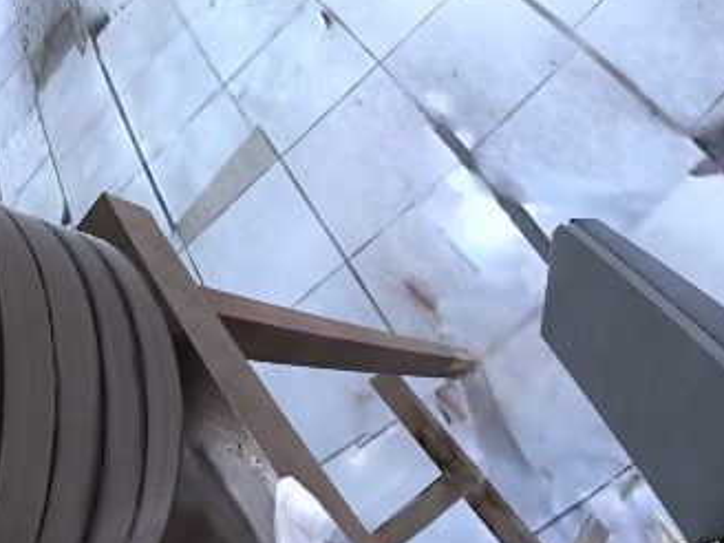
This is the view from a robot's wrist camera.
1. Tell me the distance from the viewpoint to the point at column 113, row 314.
26.1 cm
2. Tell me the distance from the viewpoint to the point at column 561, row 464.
97.5 cm
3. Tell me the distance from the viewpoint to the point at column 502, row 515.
76.3 cm
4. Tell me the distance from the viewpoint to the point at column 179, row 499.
32.0 cm
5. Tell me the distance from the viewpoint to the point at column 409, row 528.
80.0 cm
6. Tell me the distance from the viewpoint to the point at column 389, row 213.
121.2 cm
